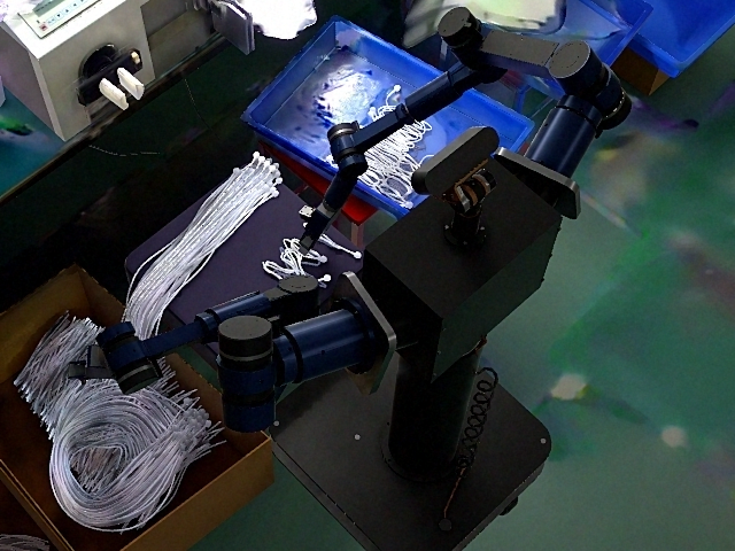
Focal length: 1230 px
How far from the camera would you say the red stool at (308, 181) is? Give it in metres. Just the number. 3.05
Is distance camera to point (449, 187) smaller than 5m? yes
I want to know how far point (617, 18) is from the camera. Give it in metres. Just the number. 3.53
Range to point (619, 99)? Give it in metres. Just the number. 2.24
How far back from the lens is point (216, 192)? Give it in metres. Just the number. 2.94
How far from the camera would you say point (441, 122) is? Give it in metres. Just the number. 3.15
